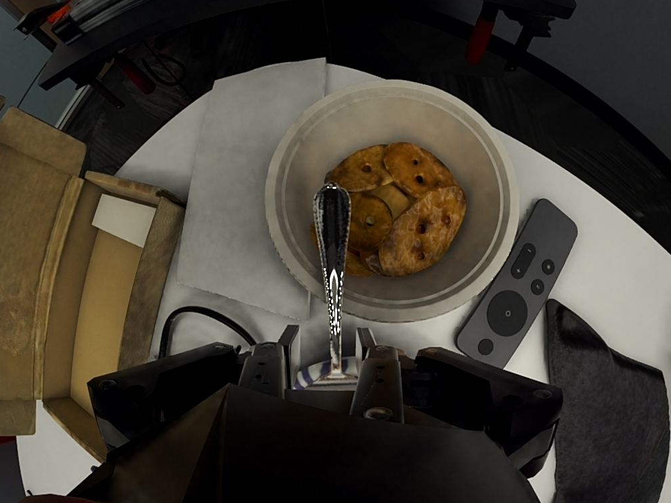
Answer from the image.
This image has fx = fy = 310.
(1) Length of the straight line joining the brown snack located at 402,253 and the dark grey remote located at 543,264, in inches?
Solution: 4.5 inches
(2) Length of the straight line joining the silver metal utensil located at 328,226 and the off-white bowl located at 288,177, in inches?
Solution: 2.3 inches
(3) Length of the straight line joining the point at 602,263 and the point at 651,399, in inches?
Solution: 5.8 inches
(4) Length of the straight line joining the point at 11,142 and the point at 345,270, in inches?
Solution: 12.4 inches
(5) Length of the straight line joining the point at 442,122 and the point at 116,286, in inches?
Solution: 12.5 inches
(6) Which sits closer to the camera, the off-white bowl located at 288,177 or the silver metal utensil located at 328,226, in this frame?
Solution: the silver metal utensil
